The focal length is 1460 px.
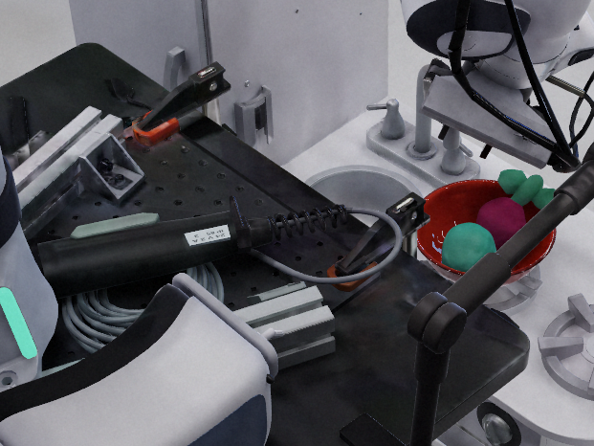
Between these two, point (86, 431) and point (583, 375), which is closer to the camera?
point (86, 431)

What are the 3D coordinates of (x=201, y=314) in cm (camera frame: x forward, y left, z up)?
(101.6, 6.6, -6.3)

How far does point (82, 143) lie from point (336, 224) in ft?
0.81

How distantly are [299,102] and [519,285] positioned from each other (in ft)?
1.19

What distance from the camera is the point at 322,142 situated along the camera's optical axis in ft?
6.07

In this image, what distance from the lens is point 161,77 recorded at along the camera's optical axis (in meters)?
1.71

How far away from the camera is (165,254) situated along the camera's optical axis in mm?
1185

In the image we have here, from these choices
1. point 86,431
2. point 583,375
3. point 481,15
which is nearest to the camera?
point 86,431

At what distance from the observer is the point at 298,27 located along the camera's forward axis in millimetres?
1711

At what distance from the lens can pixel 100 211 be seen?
129.1cm

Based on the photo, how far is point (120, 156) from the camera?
1.31 meters

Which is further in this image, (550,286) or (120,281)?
(550,286)

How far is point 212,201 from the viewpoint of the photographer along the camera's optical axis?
129.6 cm

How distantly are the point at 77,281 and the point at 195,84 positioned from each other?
0.27 meters

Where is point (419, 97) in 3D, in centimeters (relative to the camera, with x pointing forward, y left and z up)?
(173.8, -14.5, 14.9)

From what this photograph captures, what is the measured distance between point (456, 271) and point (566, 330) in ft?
0.47

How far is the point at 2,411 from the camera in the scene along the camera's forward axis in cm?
96.8
